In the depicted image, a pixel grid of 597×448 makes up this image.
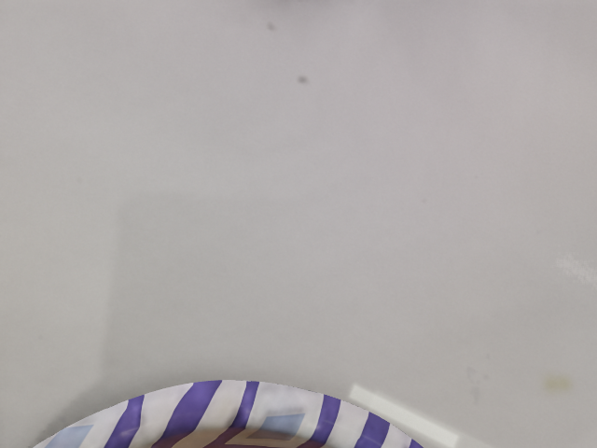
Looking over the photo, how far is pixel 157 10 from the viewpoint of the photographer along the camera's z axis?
222mm

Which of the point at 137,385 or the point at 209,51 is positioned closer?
the point at 137,385

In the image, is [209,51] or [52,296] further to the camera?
[209,51]

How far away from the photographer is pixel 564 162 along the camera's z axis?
0.229 metres

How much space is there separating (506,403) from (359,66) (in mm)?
120

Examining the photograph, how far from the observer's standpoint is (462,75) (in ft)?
0.760

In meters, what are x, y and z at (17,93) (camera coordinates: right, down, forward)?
(-0.089, -0.041, 0.208)

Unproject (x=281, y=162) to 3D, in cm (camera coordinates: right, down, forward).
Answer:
(-0.6, -2.0, 21.4)

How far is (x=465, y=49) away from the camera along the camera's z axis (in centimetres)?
23.5

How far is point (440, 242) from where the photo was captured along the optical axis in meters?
0.215

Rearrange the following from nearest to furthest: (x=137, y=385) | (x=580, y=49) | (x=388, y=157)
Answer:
(x=137, y=385) < (x=388, y=157) < (x=580, y=49)

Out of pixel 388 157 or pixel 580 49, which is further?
pixel 580 49

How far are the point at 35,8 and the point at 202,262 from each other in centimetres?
10.1

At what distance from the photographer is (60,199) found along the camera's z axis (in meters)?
0.201

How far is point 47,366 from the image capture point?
0.189 meters

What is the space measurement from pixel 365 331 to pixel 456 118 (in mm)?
81

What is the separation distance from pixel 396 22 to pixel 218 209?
0.093 meters

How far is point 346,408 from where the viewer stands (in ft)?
0.526

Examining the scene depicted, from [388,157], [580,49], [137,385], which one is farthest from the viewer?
[580,49]

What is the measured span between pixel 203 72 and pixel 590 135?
0.136m

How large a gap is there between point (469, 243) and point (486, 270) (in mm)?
10

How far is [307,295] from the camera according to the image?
0.672 ft

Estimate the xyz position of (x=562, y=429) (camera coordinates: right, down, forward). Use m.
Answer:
(0.082, 0.064, 0.205)
